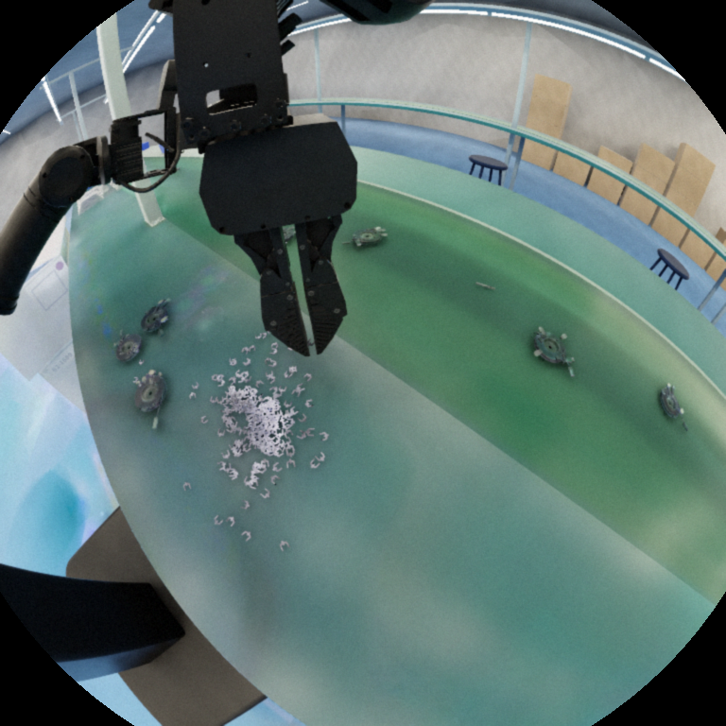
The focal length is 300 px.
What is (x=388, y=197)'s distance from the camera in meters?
0.513

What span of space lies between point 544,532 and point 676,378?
0.350 meters

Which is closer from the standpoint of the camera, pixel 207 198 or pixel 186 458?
pixel 207 198

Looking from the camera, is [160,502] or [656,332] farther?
[656,332]

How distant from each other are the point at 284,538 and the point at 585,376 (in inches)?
13.35

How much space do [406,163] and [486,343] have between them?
639 mm

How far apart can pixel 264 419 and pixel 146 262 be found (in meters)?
0.415

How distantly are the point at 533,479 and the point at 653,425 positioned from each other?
8.07 inches

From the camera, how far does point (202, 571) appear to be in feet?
0.535

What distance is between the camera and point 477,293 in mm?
341

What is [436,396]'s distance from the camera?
10.15 inches

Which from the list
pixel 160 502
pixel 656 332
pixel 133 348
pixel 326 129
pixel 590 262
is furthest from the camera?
pixel 590 262

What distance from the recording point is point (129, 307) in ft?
1.109

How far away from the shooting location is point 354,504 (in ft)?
0.662

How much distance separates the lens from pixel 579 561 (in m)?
0.158

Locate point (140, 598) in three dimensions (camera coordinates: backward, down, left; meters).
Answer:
(-0.334, 0.473, 0.446)

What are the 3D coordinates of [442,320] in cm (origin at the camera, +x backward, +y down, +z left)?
(-31.3, -4.6, -8.7)

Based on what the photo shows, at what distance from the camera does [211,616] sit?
141 millimetres

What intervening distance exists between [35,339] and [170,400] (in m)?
0.800

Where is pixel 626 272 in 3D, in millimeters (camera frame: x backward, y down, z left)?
(-405, -181, -527)

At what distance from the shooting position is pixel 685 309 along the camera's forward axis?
359mm

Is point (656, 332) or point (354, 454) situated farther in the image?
point (656, 332)

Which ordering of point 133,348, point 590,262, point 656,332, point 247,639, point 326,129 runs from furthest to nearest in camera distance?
1. point 590,262
2. point 656,332
3. point 133,348
4. point 247,639
5. point 326,129
